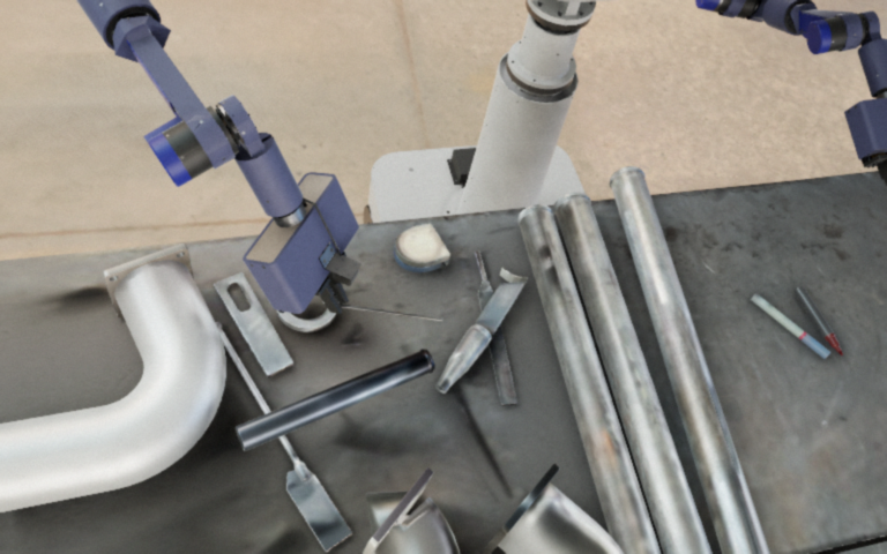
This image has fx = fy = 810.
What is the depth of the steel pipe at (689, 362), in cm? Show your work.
Physical size ≈ 5.3 cm
Edge pixels: (666, 370), (704, 358)
Size in pixels = √((704 - 666)² + (370 - 358)²) = 40 px
Distance from the camera = focal length × physical size / size in pixels = 810 × 5.3 / 40 = 107.3 cm
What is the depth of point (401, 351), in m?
1.11
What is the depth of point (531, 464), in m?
1.04
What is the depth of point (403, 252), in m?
1.17
